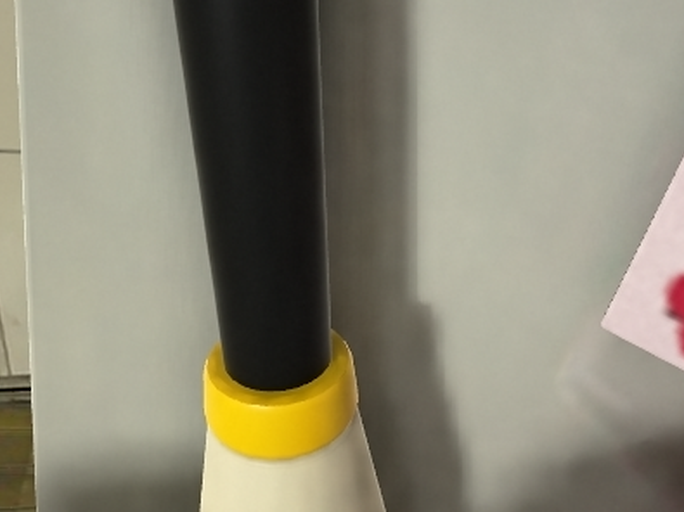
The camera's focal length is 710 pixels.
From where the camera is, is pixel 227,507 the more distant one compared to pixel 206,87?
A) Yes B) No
A
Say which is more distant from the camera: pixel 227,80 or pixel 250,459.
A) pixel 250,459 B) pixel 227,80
A
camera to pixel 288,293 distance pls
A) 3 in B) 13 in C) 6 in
A
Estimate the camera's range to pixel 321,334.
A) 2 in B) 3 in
B
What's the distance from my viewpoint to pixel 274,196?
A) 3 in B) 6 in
A
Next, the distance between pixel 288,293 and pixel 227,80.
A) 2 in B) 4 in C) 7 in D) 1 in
D
